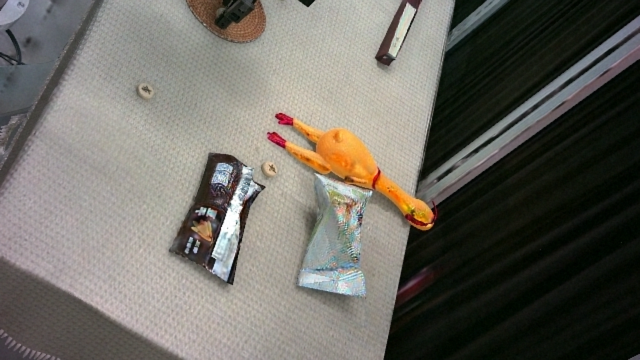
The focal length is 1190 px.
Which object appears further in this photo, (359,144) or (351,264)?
(359,144)

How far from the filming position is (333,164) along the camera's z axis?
1870 mm

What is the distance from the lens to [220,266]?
164.7cm

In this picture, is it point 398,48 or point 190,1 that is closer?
point 190,1

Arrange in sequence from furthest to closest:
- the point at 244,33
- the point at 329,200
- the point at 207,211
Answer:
the point at 244,33 → the point at 329,200 → the point at 207,211

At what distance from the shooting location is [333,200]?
1.777m

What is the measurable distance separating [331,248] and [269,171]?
15.5 cm

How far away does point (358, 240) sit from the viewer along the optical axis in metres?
1.782

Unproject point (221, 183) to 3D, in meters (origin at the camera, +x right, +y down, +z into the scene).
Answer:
(-0.141, 0.005, 1.703)

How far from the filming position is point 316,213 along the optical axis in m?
1.820

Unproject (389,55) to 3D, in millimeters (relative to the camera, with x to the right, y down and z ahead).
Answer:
(124, -222, 2118)

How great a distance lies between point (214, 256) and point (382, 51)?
2.159 feet

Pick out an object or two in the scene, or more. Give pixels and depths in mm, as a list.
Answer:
- rubber chicken [343,159]: 1865 mm
- dark brown snack bag [211,215]: 1666 mm

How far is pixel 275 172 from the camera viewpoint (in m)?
1.815

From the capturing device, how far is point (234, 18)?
1.850m

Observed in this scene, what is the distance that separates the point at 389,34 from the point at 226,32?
386 mm

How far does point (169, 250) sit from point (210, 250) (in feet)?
0.196

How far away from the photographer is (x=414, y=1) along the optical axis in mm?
2278
